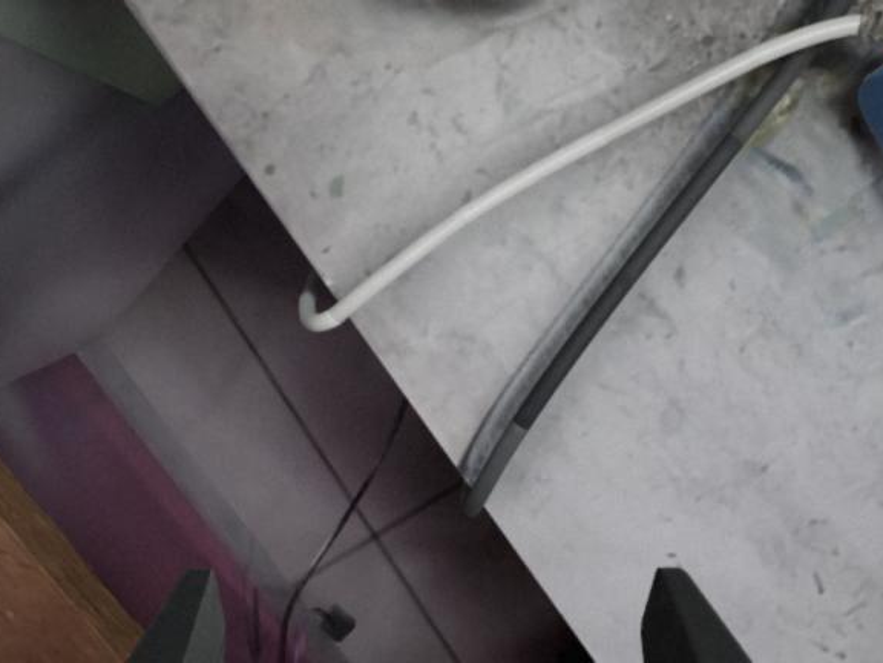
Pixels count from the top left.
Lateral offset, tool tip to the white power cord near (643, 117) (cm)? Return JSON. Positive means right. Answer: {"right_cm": 4.2}
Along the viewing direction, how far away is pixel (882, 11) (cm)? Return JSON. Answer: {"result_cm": 18.0}
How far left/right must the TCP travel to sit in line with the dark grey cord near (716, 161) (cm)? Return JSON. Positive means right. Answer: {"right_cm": 5.8}
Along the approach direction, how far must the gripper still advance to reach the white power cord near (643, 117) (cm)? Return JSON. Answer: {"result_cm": 9.9}
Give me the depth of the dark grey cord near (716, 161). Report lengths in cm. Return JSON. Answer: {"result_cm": 19.8}
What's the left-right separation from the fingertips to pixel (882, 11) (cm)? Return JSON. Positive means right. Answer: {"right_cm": 8.2}
